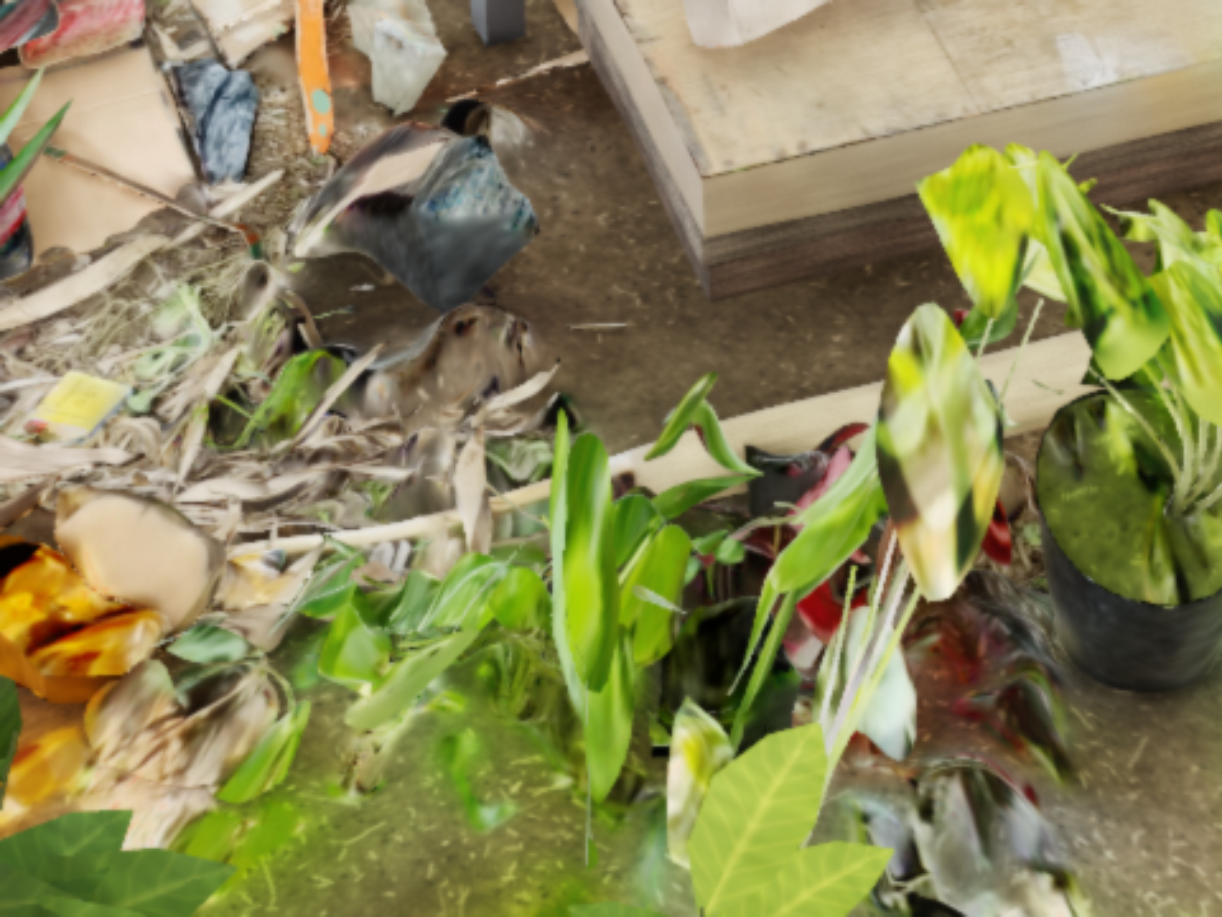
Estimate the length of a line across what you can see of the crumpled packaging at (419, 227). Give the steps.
Physical size ~ 14.3 cm
Endpoints: (399, 279), (457, 135)
Size in the image = sqrt((457 - 399)**2 + (279 - 135)**2) = 155 px
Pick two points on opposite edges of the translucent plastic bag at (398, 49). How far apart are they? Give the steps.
Physical size ~ 6.5 cm
Endpoints: (372, 59), (434, 36)
Size in the image = sqrt((434 - 372)**2 + (59 - 36)**2) = 66 px
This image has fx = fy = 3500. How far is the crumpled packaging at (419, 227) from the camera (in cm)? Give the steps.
Distance from the camera = focal length * physical size / size in the image = 3500 * 14.3 / 155 = 322.9 cm
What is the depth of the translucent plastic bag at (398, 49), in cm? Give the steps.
Distance from the camera = focal length * physical size / size in the image = 3500 * 6.5 / 66 = 344.7 cm
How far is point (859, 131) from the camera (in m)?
3.032
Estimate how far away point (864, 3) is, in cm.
314.3
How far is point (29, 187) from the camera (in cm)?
339.7
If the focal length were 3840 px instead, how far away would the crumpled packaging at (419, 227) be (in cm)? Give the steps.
Distance from the camera = focal length * physical size / size in the image = 3840 * 14.3 / 155 = 354.3 cm
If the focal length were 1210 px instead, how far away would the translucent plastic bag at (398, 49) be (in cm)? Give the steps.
Distance from the camera = focal length * physical size / size in the image = 1210 * 6.5 / 66 = 119.2 cm
